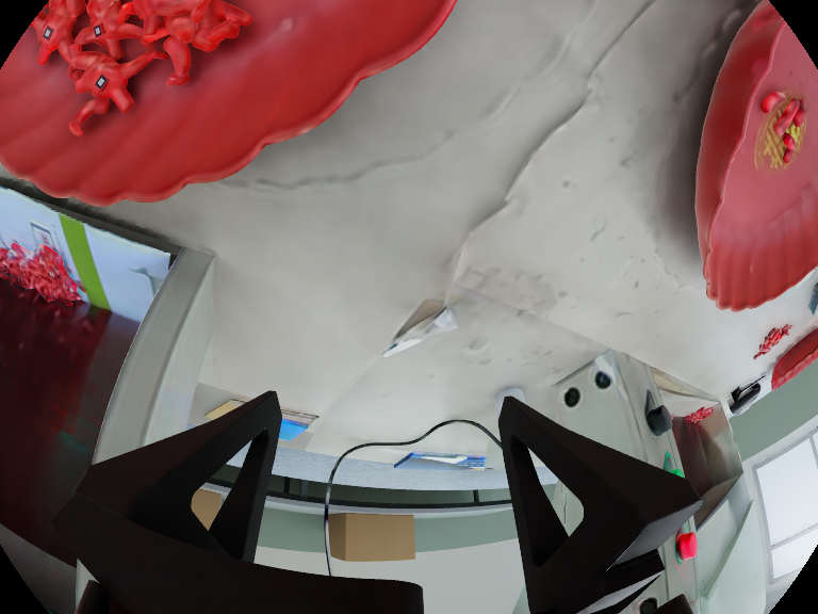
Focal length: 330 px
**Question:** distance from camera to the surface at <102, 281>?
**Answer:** 15.9 centimeters

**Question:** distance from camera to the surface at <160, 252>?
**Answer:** 14.5 centimeters

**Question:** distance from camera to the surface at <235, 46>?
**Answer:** 8.3 centimeters

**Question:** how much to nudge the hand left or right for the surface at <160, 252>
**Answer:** 13.3 centimeters left

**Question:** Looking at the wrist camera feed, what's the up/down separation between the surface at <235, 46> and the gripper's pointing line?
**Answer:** 13.8 centimeters up

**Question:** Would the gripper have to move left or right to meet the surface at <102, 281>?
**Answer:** Left

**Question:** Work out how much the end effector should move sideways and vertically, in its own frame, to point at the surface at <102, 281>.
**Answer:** 21.0 centimeters left, 3.3 centimeters up

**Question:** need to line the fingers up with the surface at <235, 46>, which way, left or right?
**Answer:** Left

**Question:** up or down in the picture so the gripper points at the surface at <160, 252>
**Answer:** Up

